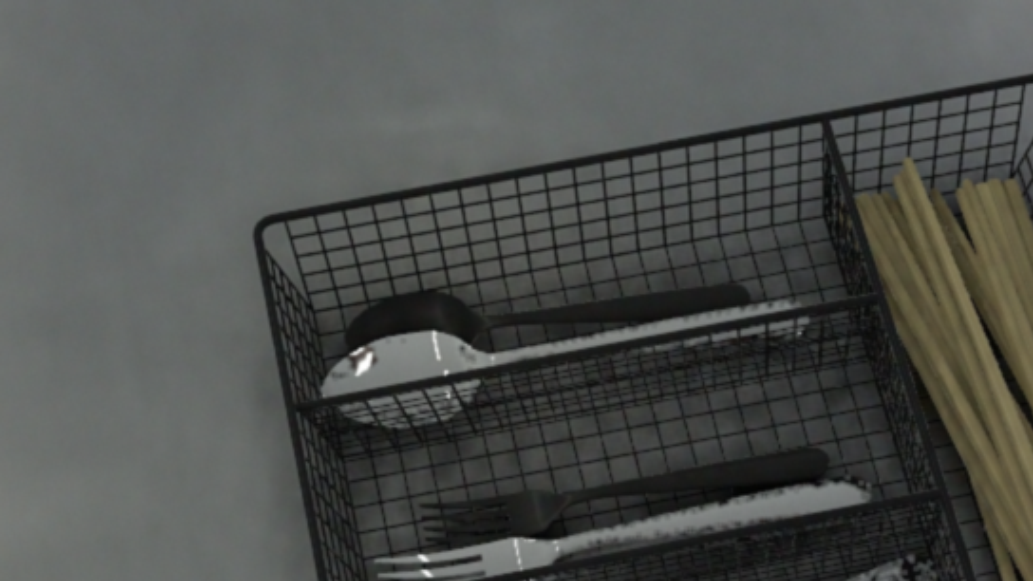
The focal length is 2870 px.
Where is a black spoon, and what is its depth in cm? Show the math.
Pixel: (469, 325)
Endpoints: (351, 322), (717, 310)
Apparent size = √((717 − 351)² + (322 − 310)²) = 366 px
Actual size ≈ 14.4 cm
Distance from the camera = focal length × actual size / apparent size = 2870 × 14.4 / 366 = 112.9 cm
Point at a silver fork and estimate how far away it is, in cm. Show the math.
Pixel: (506, 549)
Endpoints: (381, 577), (871, 489)
Apparent size = √((871 − 381)² + (577 − 489)²) = 498 px
Actual size ≈ 18.8 cm
Distance from the camera = focal length × actual size / apparent size = 2870 × 18.8 / 498 = 108.3 cm
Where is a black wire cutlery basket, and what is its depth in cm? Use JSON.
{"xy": [304, 409], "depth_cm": 106.5}
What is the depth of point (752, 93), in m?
1.197
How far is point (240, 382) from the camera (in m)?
1.130
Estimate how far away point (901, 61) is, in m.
1.203
